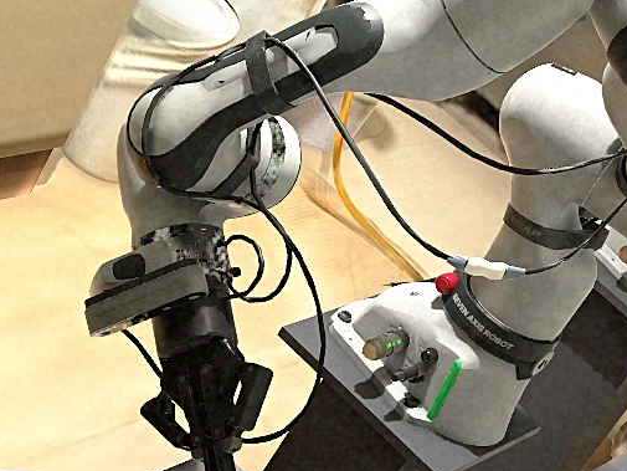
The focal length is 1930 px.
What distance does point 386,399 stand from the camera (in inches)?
80.39

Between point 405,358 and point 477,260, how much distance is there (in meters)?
0.508

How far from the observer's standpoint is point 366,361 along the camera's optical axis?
206.7 centimetres

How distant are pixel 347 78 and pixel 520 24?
0.151m

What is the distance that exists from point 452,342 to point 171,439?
1.337 feet

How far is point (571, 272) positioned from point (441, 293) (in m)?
0.161

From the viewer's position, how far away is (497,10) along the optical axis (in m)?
1.588

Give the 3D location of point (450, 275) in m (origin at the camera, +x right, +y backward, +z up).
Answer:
(0.143, -2.035, -0.042)

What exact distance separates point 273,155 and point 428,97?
160 mm

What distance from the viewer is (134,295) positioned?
1.688 m

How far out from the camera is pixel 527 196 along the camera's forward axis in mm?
1946

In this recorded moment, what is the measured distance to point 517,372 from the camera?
2.020m

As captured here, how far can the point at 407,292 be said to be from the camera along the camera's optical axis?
2078mm

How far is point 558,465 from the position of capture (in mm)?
2652

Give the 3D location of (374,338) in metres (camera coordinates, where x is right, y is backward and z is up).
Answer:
(0.063, -2.012, -0.107)

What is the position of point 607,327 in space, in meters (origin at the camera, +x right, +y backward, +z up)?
(0.391, -2.578, -0.122)

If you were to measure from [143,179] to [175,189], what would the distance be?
34mm

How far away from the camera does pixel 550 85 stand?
1.922 metres
